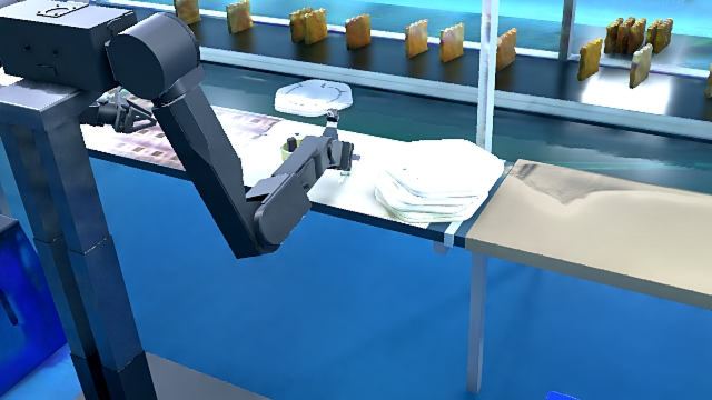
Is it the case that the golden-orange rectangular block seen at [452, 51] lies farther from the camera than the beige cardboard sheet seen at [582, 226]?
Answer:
Yes
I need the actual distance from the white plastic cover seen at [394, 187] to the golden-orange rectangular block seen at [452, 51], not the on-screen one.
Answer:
1.03 m
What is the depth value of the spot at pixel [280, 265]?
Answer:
2.87 m
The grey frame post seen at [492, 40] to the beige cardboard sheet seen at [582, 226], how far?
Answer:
0.47 m
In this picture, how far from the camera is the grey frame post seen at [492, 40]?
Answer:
1.67 m
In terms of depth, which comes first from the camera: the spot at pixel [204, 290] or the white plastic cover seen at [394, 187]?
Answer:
The white plastic cover seen at [394, 187]
